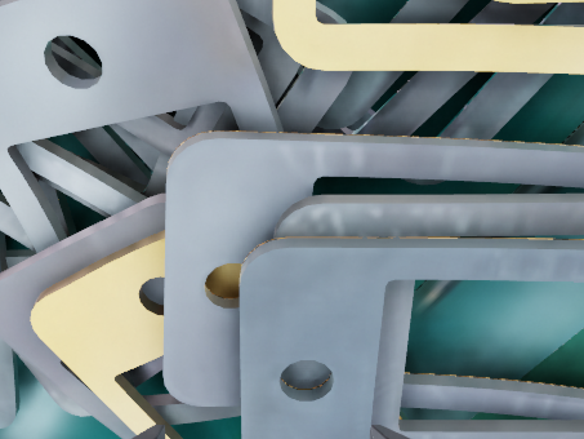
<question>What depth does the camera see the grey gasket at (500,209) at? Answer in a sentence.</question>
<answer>That's 18.7 cm.</answer>
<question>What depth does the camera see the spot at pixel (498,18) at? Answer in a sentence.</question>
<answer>That's 17.8 cm.</answer>
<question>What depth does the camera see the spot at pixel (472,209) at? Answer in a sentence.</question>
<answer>That's 18.6 cm.</answer>
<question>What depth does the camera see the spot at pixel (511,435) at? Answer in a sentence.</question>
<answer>That's 23.1 cm.</answer>
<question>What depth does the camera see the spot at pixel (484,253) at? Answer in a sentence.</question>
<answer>That's 18.6 cm.</answer>
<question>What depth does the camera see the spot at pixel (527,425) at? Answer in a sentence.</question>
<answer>That's 23.3 cm.</answer>
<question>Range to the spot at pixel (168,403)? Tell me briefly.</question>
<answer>About 25.7 cm from the camera.</answer>
